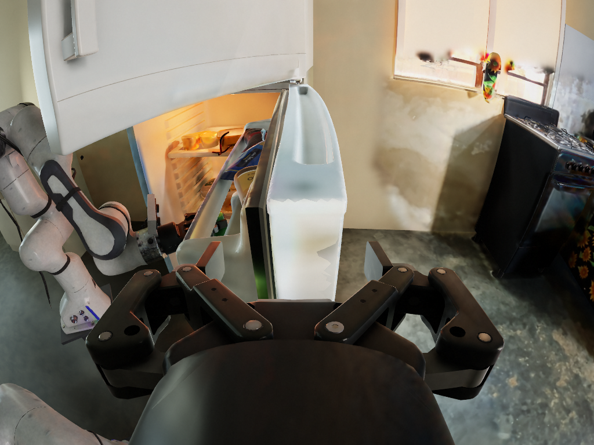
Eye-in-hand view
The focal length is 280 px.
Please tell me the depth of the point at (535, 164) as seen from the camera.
1.06 meters
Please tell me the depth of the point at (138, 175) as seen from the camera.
0.89 meters
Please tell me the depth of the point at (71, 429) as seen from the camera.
0.22 meters
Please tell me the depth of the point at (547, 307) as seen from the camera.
1.18 meters
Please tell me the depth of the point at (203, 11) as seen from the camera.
0.29 meters
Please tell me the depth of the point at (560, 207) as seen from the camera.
1.05 meters
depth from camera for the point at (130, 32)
0.22 meters
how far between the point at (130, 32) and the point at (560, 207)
1.79 meters
